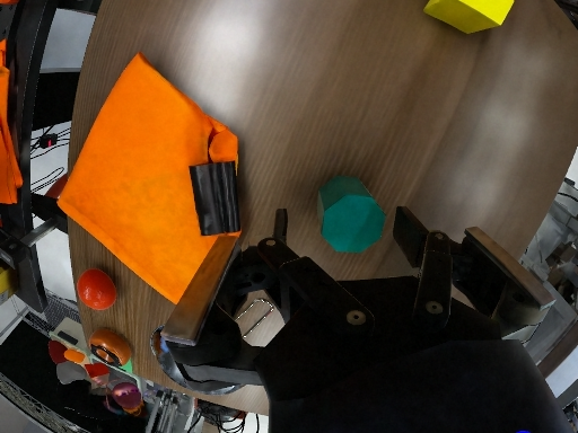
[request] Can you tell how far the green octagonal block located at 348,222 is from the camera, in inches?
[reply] 6.2 inches
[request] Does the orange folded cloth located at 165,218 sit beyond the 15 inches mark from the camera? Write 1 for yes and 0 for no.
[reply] 0
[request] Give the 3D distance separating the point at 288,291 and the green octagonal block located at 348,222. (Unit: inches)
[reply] 2.8 inches
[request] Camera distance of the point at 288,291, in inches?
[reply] 3.9 inches
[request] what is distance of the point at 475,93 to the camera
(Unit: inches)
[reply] 6.1 inches
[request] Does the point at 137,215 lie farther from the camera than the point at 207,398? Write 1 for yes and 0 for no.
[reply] 0
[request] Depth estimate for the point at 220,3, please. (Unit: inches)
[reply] 5.4 inches
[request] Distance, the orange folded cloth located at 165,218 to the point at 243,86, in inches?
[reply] 4.2 inches
